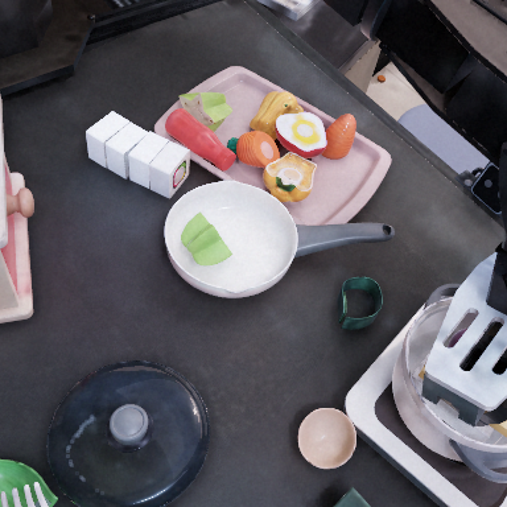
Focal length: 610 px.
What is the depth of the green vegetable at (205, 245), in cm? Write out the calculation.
Actual size ≈ 4.7 cm
Endpoints: (188, 220), (217, 263)
Size in pixels = sqrt((217 - 188)^2 + (263 - 220)^2) = 52 px
Distance from the camera = focal length * actual size / size in pixels = 610 * 4.7 / 52 = 55.1 cm
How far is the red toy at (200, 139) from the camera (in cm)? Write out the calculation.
Actual size ≈ 7.8 cm
Endpoints: (169, 115), (232, 164)
Size in pixels = sqrt((232 - 169)^2 + (164 - 115)^2) = 80 px
Distance from the camera = focal length * actual size / size in pixels = 610 * 7.8 / 80 = 59.5 cm
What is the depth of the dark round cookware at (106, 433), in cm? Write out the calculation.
Actual size ≈ 11.3 cm
Endpoints: (47, 433), (209, 433)
Size in pixels = 209 - 47 = 162 px
Distance from the camera = focal length * actual size / size in pixels = 610 * 11.3 / 162 = 42.5 cm
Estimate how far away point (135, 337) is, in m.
0.49
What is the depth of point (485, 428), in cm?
43.7
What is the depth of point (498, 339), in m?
0.34
